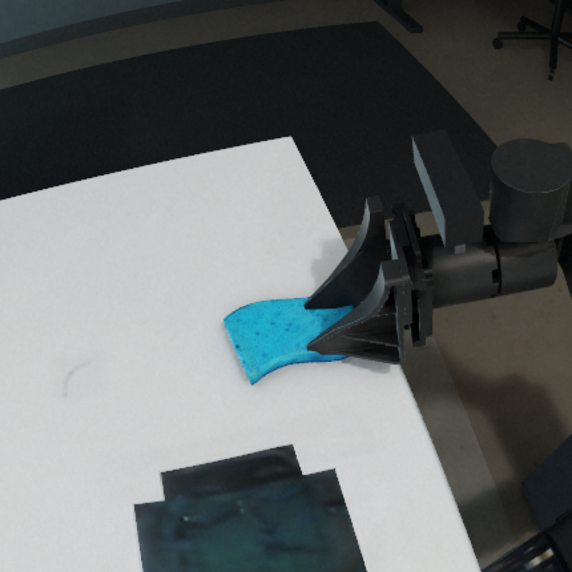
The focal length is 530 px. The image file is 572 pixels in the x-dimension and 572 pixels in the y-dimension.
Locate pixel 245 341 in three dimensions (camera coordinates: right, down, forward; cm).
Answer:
(-3.4, 4.7, 44.4)

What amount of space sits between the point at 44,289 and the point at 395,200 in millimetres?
1339

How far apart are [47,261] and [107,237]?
0.236 ft

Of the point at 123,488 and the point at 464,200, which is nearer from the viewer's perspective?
the point at 464,200

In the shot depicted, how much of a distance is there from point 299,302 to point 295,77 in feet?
6.47

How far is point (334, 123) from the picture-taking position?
6.433 ft

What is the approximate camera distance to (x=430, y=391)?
4.063ft

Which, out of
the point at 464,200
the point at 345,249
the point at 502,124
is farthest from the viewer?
the point at 502,124

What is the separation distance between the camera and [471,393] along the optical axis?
4.033 feet

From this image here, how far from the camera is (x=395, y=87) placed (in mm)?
2133

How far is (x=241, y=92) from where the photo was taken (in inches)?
84.33

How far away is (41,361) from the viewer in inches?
17.71

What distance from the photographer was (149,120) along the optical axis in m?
2.04

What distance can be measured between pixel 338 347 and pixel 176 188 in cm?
29.4

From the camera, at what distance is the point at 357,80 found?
7.139 feet

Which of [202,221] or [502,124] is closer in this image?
[202,221]

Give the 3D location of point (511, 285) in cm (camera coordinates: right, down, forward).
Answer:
(17.1, 0.1, 37.5)
